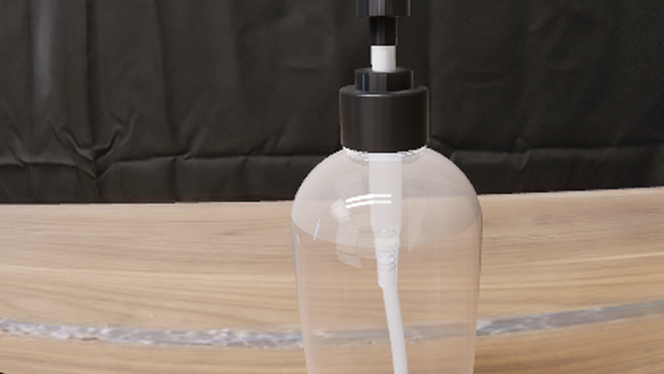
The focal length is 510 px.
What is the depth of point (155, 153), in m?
0.536
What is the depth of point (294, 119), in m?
0.535
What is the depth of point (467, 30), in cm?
52.7
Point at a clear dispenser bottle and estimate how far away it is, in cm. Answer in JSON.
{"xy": [373, 299], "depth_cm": 15.6}
